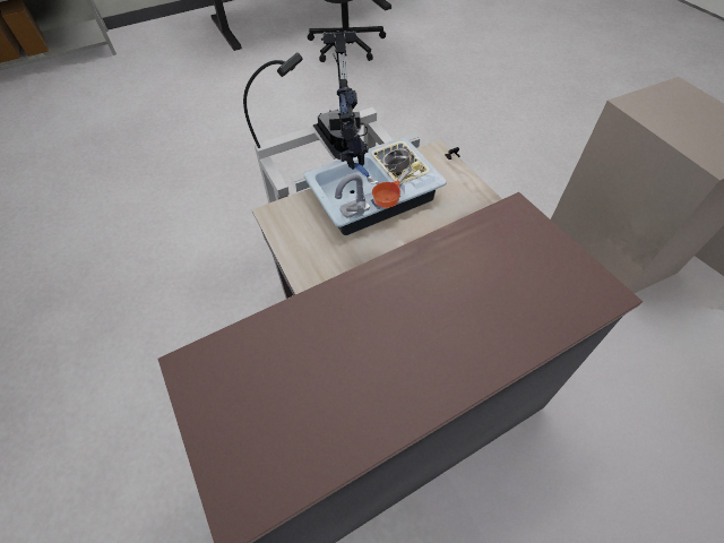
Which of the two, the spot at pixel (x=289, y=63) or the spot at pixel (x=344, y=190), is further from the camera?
The spot at pixel (x=344, y=190).
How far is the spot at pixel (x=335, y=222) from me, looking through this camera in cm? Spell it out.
One hundred thirty-four centimetres.
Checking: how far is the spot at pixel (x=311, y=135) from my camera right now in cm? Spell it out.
One hundred sixty-nine centimetres.
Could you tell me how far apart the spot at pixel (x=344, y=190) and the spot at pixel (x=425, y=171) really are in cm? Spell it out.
Twenty-eight centimetres.
